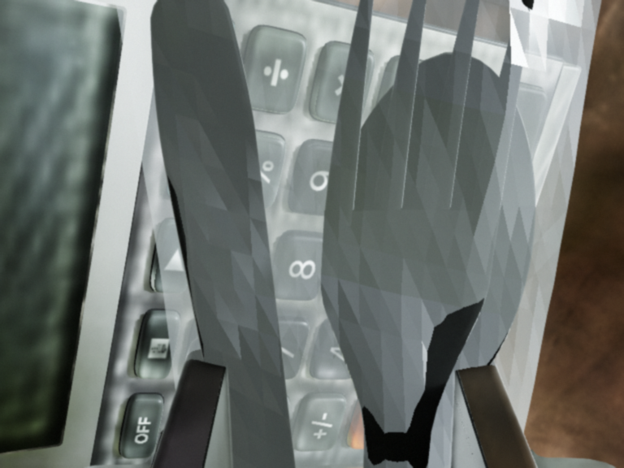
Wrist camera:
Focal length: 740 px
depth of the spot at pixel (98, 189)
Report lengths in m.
0.125 meters
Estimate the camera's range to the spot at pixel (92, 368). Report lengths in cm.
13.7 centimeters
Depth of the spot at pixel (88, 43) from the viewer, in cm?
11.5 centimeters
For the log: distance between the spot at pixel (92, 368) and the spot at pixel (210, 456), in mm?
54 millimeters
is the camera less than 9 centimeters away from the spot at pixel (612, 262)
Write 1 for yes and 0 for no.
0
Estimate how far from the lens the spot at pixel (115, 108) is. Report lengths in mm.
121 millimeters
